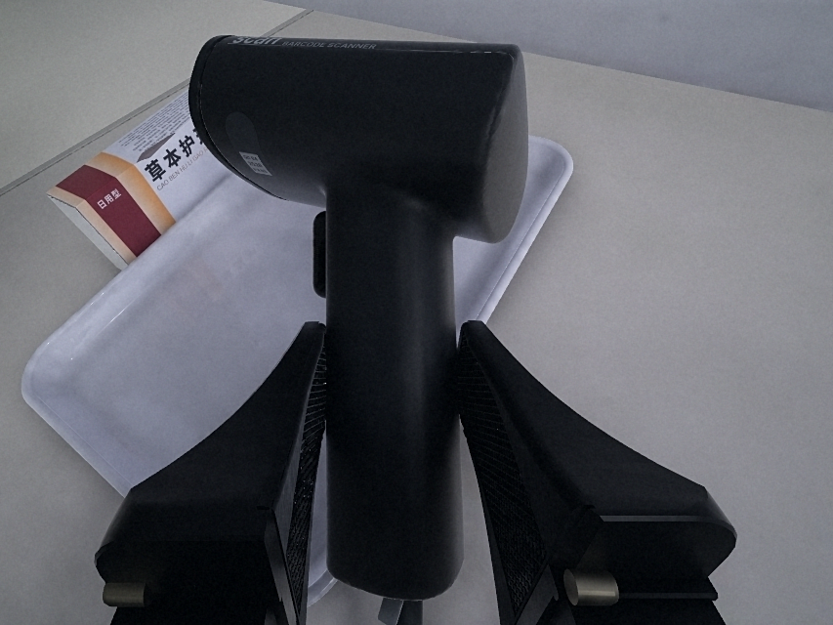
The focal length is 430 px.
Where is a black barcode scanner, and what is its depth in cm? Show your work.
Position in the image: (333, 104)
Opposite edges: (344, 583), (360, 40)
Span in the image = sqrt((360 - 344)^2 + (583 - 40)^2) = 543 px
True span: about 13.4 cm
Distance from the camera = focal length * true span / span in the image = 430 * 13.4 / 543 = 10.6 cm
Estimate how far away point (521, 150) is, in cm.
12.7
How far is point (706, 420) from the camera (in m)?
0.158
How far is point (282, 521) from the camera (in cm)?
6.6
